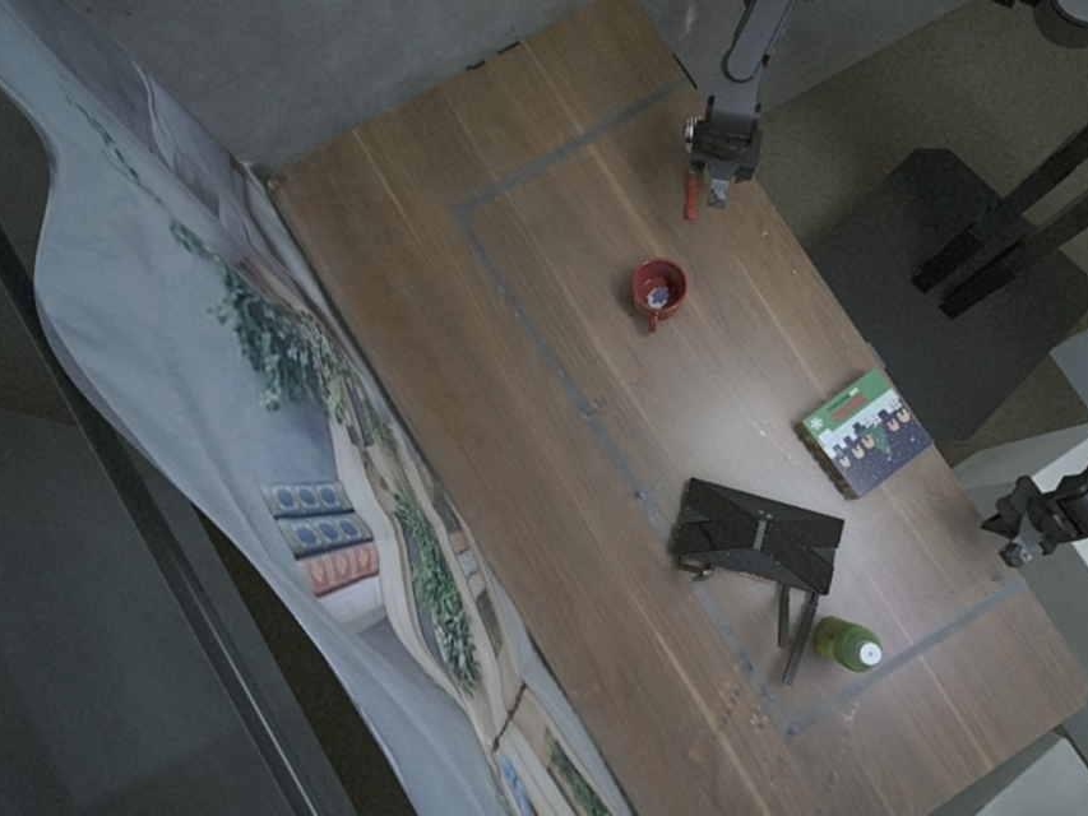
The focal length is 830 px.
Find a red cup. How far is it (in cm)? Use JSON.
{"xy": [653, 274], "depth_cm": 141.4}
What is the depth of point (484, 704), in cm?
92.6
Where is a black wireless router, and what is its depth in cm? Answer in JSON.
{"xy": [704, 528], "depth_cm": 133.7}
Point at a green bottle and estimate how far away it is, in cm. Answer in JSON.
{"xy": [827, 636], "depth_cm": 126.3}
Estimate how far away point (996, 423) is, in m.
2.308
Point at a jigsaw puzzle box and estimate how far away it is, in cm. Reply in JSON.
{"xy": [869, 423], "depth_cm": 135.0}
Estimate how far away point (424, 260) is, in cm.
142.5
